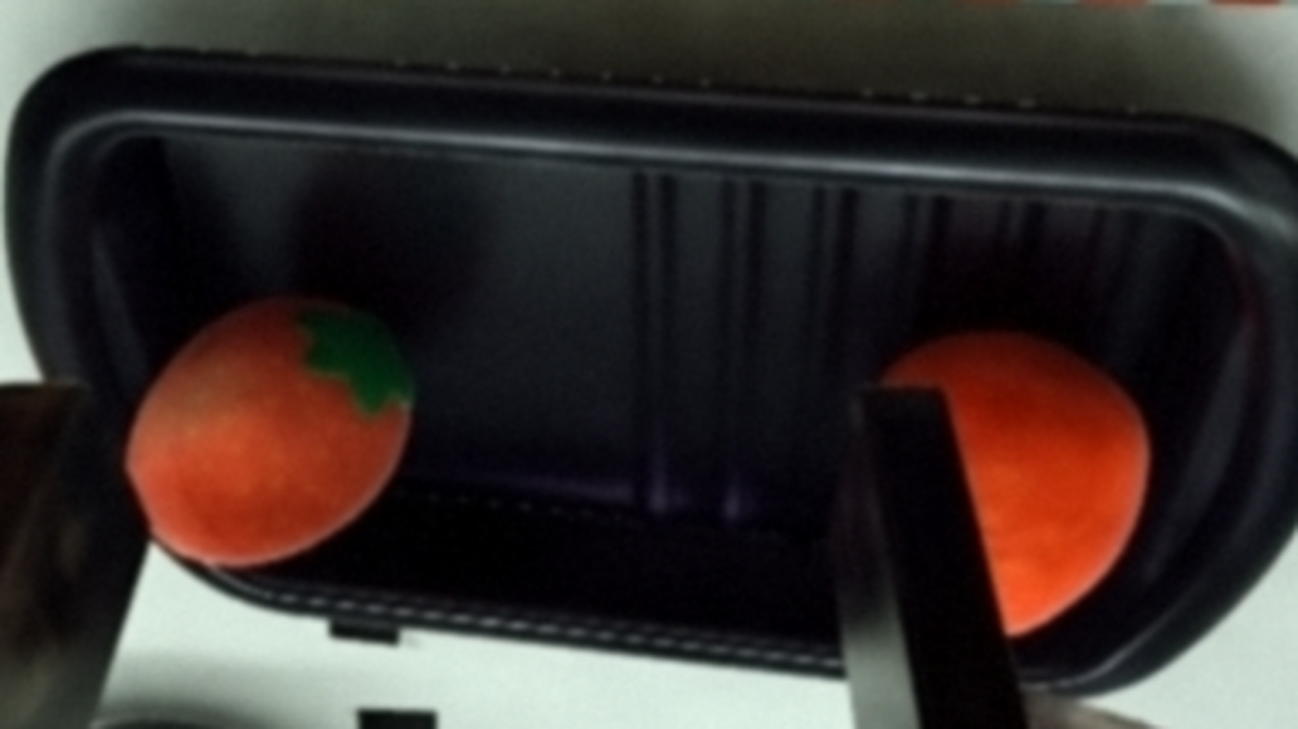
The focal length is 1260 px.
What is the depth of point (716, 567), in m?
0.30
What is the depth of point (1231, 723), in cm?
32.6
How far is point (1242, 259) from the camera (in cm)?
20.6
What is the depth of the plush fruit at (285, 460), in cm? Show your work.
Real size ≈ 4.7 cm
Edge pixels: (216, 322), (325, 539)
Size in the image = √((325 - 216)² + (539 - 322)²) = 243 px
Depth = focal length × real size / size in the image = 1260 × 4.7 / 243 = 24.4 cm
